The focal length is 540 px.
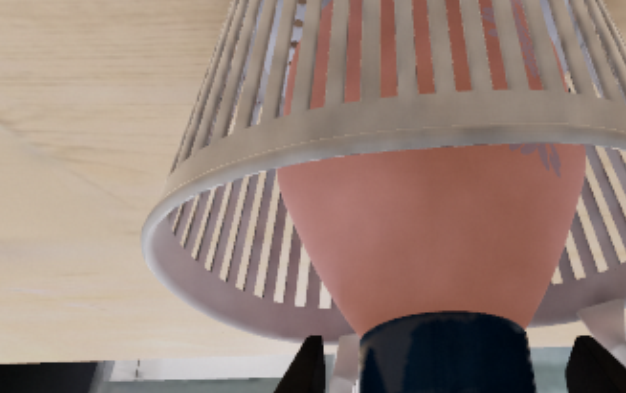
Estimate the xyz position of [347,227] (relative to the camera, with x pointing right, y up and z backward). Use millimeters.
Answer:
(8, -7, -118)

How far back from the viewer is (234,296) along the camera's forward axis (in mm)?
178

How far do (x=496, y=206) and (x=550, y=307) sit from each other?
7.3cm

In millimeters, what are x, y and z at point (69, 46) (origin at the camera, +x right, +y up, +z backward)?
(-86, 54, -208)

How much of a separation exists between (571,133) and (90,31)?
0.172 metres

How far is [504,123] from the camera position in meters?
0.092

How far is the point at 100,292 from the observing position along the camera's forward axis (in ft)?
1.262

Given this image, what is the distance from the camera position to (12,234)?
32.5 centimetres

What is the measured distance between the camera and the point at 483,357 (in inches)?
3.80

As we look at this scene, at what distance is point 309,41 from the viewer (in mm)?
119

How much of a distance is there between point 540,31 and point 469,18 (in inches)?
0.59

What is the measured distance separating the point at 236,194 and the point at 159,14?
0.218ft

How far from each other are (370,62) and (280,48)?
0.080ft

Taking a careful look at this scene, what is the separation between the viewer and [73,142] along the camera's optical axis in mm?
254

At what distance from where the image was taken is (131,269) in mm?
354

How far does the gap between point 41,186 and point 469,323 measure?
24.6 centimetres

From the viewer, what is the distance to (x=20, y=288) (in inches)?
15.17

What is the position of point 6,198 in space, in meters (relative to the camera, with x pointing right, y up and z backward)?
(-0.152, -0.001, -0.295)
